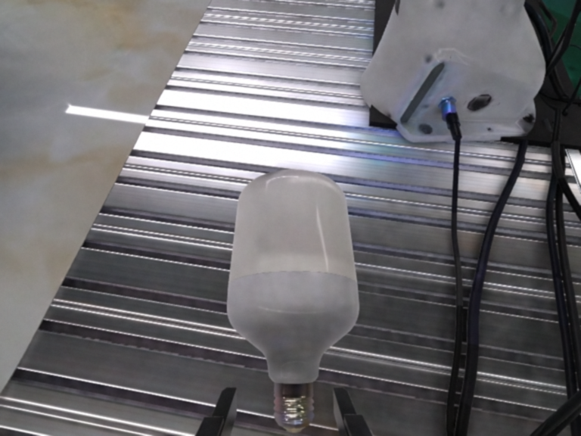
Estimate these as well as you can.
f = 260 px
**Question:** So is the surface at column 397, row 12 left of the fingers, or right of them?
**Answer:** Right for the surface at column 397, row 12.

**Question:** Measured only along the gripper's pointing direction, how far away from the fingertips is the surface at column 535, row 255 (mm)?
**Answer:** About 79 millimetres.

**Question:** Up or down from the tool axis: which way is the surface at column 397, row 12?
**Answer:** It's up in the gripper's frame.

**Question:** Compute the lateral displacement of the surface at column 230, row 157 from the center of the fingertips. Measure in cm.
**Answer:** About 7.0 centimetres to the left, I think.

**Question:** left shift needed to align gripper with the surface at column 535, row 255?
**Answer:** No.

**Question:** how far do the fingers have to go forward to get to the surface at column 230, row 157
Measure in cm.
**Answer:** That'd be 12.0 centimetres.

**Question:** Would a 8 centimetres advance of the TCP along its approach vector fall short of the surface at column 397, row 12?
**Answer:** No.

